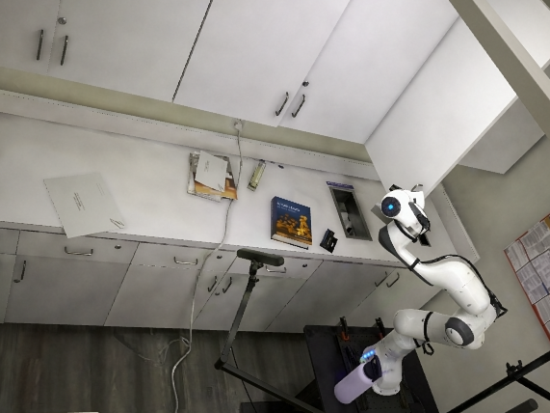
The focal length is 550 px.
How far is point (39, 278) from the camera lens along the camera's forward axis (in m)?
2.337

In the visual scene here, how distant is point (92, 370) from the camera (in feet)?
8.835

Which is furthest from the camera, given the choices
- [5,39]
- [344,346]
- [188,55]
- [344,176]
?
[344,176]

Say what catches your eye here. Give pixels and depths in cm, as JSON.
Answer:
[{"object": "large envelope", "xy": [88, 192], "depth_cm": 225.9}, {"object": "cabinet door", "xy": [364, 55], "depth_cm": 209.9}]

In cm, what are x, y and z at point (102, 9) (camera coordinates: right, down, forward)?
(-55.2, -63.0, 175.3)

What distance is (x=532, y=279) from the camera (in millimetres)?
2664

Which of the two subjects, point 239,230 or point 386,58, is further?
point 239,230

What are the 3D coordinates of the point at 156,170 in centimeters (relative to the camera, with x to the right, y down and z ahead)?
(-54.1, -16.5, 250.9)

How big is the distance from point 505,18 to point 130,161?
1.613m

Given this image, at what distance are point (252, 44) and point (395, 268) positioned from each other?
4.794 ft

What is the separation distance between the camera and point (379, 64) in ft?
7.040

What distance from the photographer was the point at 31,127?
2.355 m

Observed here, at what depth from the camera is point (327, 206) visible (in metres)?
2.860

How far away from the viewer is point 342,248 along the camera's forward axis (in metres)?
2.705

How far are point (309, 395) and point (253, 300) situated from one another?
1.812 feet

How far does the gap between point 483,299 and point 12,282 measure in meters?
1.861

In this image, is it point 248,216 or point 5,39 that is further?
point 248,216

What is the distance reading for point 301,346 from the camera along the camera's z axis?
10.872 feet
